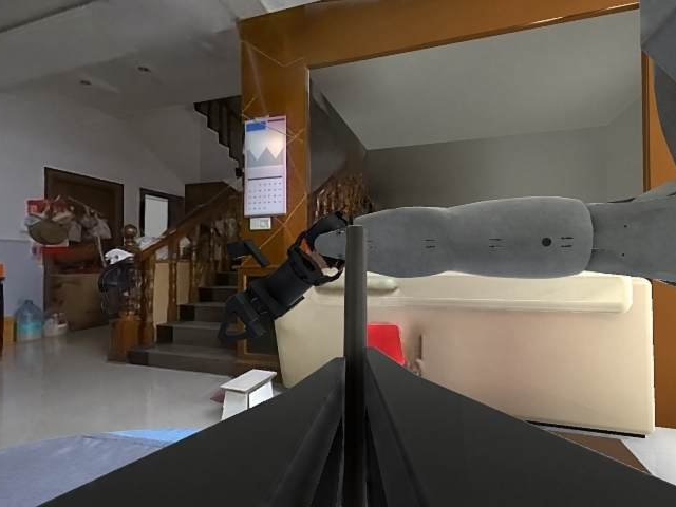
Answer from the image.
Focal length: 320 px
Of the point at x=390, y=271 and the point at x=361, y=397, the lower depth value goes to the point at x=361, y=397.
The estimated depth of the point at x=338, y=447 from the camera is 0.067 m.
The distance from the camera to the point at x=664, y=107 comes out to 0.353 m.
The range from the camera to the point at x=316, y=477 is 0.040 m.
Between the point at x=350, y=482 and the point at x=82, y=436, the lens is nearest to the point at x=350, y=482.
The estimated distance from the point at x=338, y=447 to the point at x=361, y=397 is 0.013 m.
